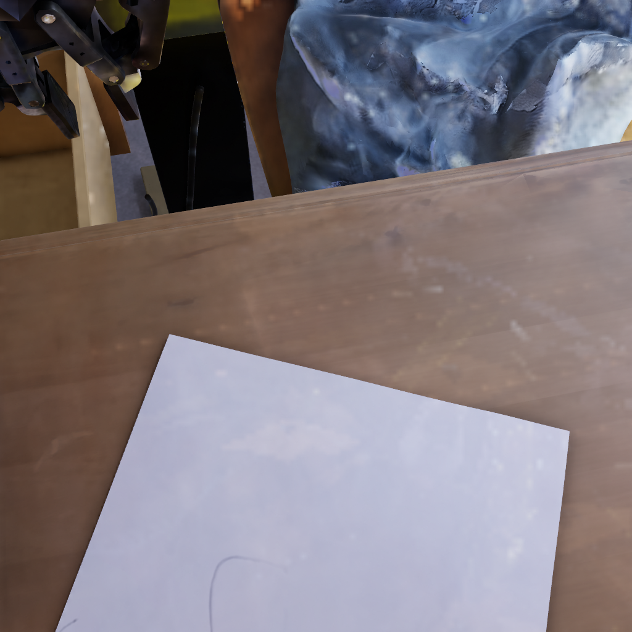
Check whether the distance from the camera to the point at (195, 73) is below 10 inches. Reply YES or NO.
NO.

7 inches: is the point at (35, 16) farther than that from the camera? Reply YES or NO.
YES.

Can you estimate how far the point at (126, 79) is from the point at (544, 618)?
About 13.2 inches.

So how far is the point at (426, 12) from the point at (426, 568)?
About 15.5 inches.

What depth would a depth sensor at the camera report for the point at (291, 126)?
About 21.3 inches.

